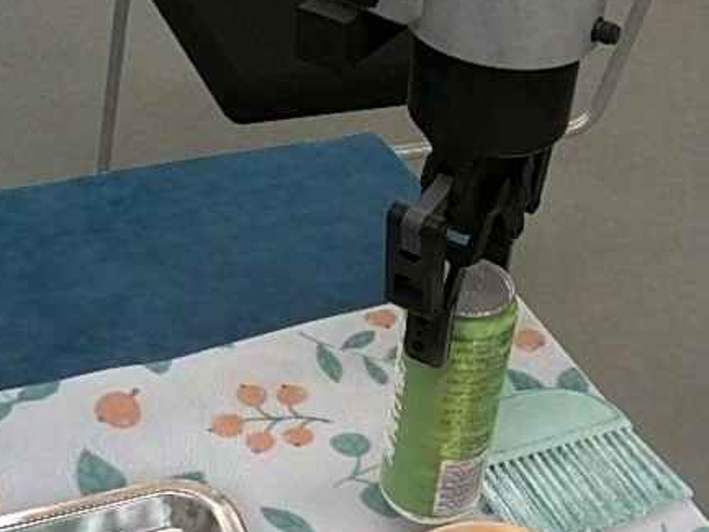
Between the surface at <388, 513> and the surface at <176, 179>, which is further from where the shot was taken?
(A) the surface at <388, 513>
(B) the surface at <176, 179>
B
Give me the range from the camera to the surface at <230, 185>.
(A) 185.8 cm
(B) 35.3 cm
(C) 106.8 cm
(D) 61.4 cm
C
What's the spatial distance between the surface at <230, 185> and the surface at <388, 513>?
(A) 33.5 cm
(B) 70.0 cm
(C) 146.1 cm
A
